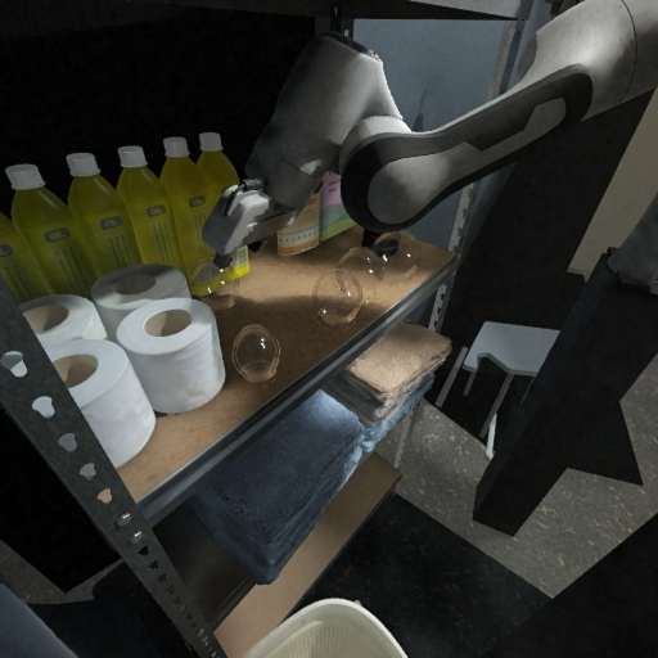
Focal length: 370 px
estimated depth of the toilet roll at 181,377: 16.0 inches
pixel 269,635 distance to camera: 22.6 inches
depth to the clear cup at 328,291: 20.7 inches
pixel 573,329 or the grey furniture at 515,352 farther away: The grey furniture at 515,352
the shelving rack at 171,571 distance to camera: 17.5 inches
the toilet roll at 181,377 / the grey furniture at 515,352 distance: 52.5 inches
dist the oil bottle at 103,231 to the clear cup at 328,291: 11.7 inches
